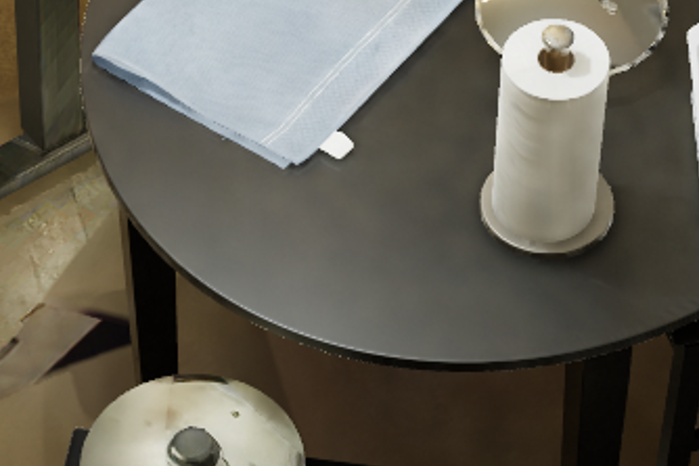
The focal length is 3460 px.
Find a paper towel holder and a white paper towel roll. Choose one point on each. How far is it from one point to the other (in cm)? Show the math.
Paper towel holder: at (488, 218), depth: about 431.2 cm
White paper towel roll: at (557, 184), depth: about 420.6 cm
Offset in the image plane: about 9.8 cm
Depth offset = 431.2 - 420.6 = 10.6 cm
Straight-line distance = sqrt(offset in the image plane^2 + depth offset^2) = sqrt(9.8^2 + 10.6^2) = 14.4 cm
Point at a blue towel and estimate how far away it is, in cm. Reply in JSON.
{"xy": [235, 51], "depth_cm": 450.8}
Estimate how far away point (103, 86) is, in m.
4.463
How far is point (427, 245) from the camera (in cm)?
429.5
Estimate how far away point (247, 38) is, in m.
4.525
